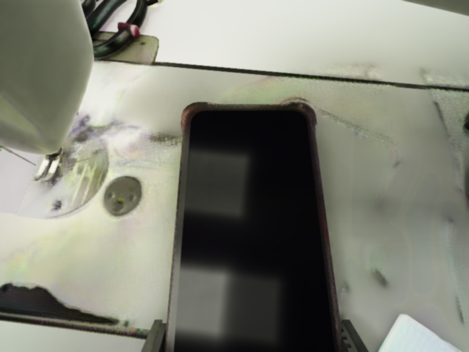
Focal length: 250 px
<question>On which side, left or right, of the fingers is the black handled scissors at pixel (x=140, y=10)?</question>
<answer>Left.</answer>
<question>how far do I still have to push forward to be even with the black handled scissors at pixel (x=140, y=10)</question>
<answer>About 13.7 cm.</answer>
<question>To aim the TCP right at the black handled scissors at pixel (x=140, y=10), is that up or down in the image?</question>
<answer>Up.</answer>
